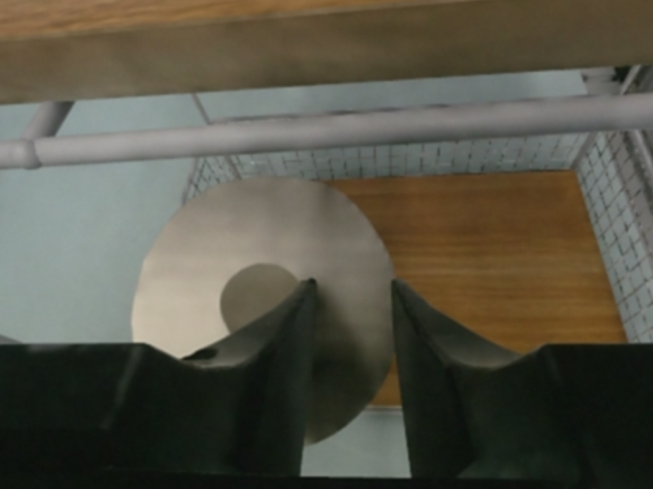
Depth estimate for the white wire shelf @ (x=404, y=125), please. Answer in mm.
44

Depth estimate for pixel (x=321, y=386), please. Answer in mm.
143

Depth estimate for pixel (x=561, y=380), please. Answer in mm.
33

